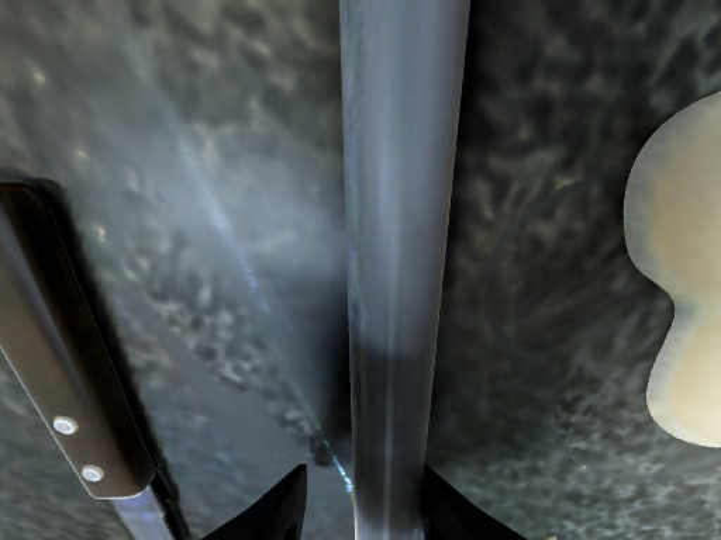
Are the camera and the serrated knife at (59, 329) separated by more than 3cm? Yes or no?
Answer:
yes
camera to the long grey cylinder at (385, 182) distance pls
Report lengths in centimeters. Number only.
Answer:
4.6
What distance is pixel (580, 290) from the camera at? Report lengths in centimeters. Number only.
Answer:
7.8
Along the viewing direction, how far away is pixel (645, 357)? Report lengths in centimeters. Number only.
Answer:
8.6
